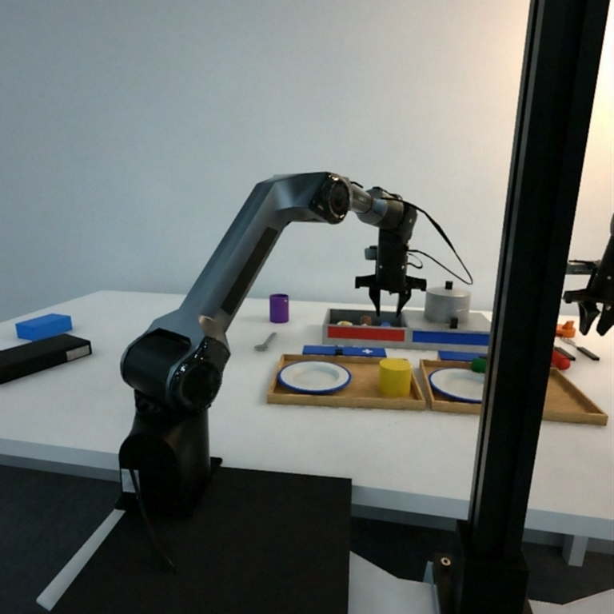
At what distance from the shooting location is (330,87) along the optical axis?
107.8 centimetres

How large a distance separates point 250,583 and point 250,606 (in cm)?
1.9

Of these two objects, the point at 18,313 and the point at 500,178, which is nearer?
the point at 500,178

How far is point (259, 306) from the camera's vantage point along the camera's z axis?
117.5 cm

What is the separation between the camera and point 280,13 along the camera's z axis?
3.465ft

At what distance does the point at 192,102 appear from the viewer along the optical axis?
1.16 metres

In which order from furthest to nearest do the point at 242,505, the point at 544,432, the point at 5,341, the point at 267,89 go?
1. the point at 267,89
2. the point at 5,341
3. the point at 544,432
4. the point at 242,505

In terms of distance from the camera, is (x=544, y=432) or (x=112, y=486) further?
(x=112, y=486)

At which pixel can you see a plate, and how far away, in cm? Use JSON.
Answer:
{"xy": [294, 379], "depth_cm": 68.6}

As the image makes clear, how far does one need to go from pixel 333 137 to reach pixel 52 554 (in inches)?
58.69

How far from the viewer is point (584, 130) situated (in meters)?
0.22

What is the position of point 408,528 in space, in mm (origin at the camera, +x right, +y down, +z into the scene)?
(335, 735, 1340)

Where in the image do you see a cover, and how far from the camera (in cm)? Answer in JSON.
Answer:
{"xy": [452, 294], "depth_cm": 84.9}

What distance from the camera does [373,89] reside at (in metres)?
1.06

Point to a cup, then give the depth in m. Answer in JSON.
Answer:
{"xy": [392, 376], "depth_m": 0.625}

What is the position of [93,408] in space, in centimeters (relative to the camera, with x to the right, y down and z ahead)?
(-31.6, 15.0, 59.9)

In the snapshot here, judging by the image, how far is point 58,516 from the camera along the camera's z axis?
1.38 m

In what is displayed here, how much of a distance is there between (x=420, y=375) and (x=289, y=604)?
48.2cm

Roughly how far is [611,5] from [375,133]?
583mm

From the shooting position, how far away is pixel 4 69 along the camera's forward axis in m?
1.23

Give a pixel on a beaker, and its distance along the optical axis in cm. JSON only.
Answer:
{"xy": [277, 312], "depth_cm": 100.5}

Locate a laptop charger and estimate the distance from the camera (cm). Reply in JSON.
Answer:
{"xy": [31, 357], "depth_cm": 70.6}
